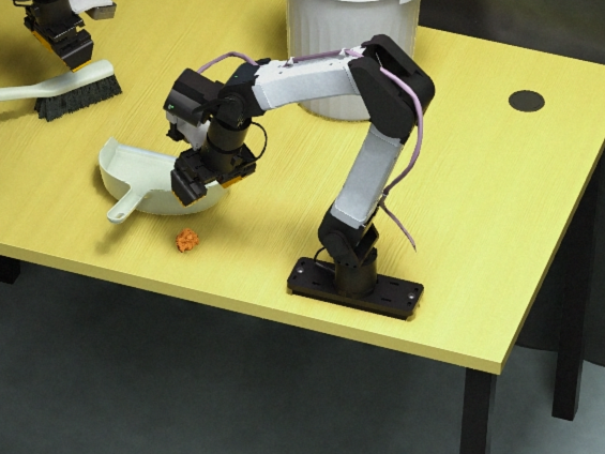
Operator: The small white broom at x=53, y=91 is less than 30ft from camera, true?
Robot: Yes.
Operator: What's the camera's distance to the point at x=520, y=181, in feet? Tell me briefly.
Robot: Approximately 15ft.
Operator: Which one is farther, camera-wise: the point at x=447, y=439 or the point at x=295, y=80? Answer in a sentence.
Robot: The more distant is the point at x=447, y=439.
